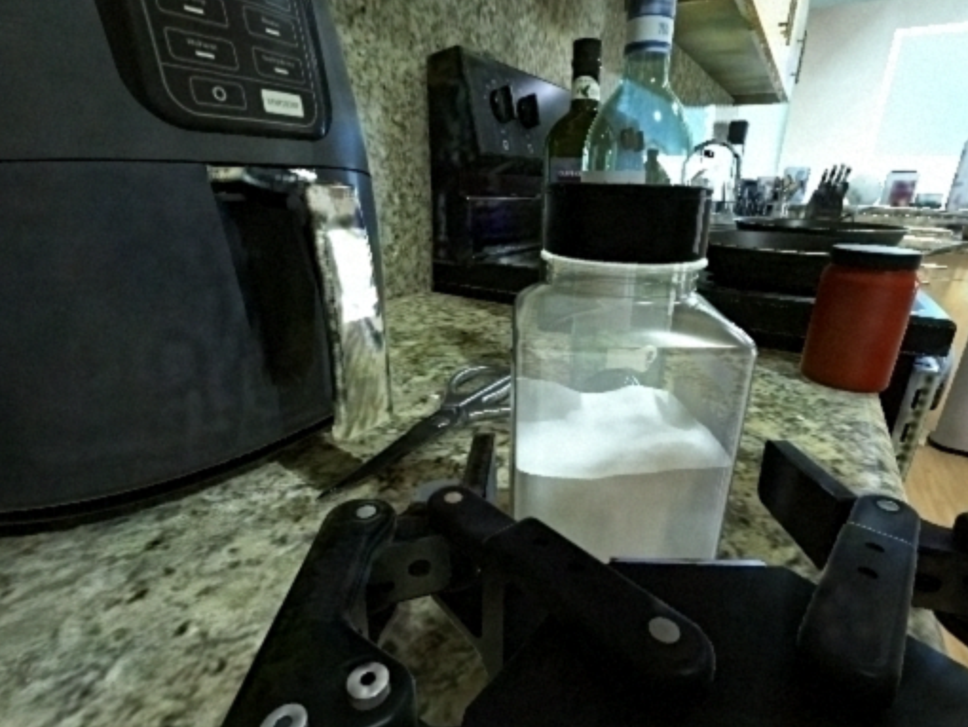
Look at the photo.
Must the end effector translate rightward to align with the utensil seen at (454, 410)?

No.

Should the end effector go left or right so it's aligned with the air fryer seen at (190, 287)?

Left.

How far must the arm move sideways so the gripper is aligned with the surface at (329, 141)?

0.15 meters left.

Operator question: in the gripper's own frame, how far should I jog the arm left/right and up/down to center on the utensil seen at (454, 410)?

0.09 meters left, 0.06 meters down.

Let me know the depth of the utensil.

0.35 meters.

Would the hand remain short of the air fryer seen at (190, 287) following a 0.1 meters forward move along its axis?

No.

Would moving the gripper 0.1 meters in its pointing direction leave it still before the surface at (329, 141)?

Yes.

